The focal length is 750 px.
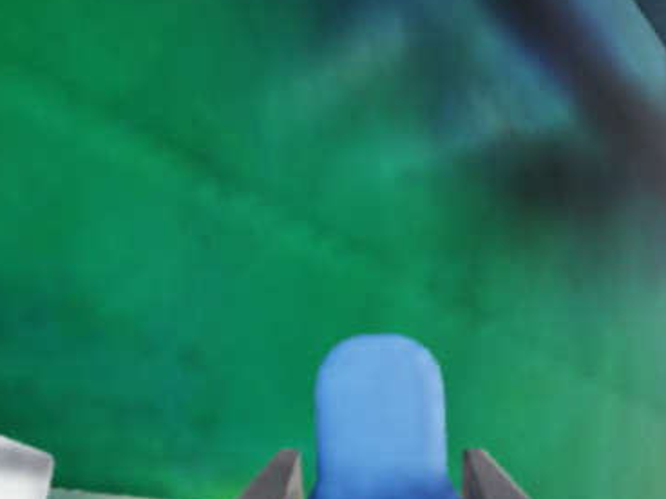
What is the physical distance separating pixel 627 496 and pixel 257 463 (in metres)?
0.315

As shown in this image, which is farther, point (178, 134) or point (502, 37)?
point (502, 37)

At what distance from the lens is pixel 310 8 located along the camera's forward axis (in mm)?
300

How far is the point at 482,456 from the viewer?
0.106 meters

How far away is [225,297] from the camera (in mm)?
255

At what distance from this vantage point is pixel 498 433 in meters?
0.368

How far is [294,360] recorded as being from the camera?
0.274 metres

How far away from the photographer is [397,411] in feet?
0.341

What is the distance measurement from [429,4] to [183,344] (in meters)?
0.211

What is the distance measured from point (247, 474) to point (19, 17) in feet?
0.515

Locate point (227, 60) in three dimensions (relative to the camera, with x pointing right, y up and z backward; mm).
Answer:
(-37, 66, -267)

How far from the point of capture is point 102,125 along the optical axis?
0.753 ft

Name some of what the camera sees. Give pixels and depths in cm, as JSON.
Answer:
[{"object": "blue strap watch", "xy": [362, 427], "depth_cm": 10.4}]

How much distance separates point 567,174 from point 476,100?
100 millimetres

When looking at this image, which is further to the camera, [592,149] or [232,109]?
[592,149]

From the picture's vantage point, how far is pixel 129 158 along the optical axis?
0.235 meters

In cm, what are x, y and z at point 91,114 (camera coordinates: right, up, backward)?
(-7.1, 4.0, -22.7)
